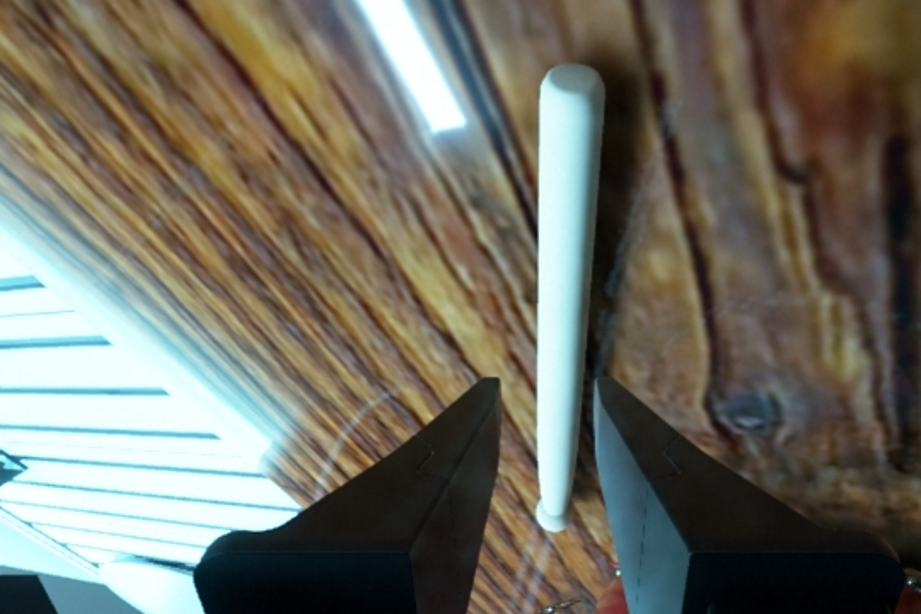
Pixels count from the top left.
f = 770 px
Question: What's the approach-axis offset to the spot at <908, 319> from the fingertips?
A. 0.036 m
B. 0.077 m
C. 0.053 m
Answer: A

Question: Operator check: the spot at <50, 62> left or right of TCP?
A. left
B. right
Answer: A

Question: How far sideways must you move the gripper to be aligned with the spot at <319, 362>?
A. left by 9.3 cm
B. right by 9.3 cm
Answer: A

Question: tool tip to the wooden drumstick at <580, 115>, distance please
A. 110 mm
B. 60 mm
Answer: B

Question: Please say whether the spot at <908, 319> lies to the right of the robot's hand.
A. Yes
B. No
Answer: A

